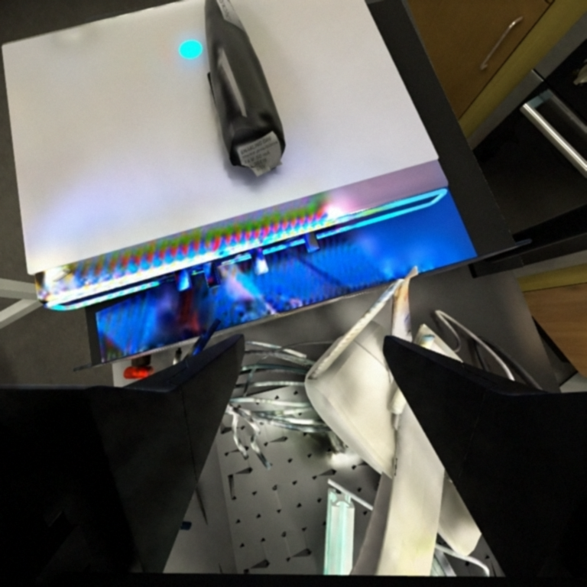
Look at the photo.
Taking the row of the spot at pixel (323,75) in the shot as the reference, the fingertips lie below it.
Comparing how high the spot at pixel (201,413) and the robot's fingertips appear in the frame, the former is lower.
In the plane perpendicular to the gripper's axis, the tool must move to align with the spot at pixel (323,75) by 1.9 cm right and 21.2 cm up.
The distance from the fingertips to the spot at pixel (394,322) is 8.6 cm.
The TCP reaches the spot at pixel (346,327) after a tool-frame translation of 6.5 cm right, 7.0 cm down and 17.1 cm forward.
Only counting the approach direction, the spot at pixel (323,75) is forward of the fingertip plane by 16.1 cm.
